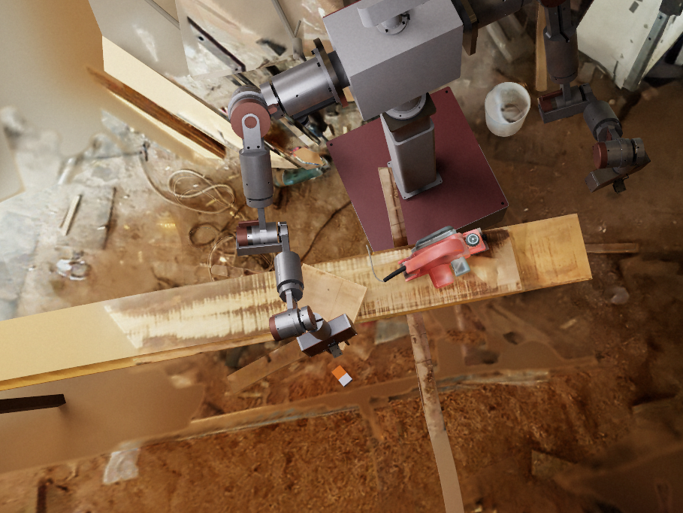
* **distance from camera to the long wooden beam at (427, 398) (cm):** 179
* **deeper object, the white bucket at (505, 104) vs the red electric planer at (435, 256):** white bucket
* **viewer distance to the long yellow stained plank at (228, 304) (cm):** 192
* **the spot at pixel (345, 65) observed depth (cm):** 136
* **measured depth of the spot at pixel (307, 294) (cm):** 186
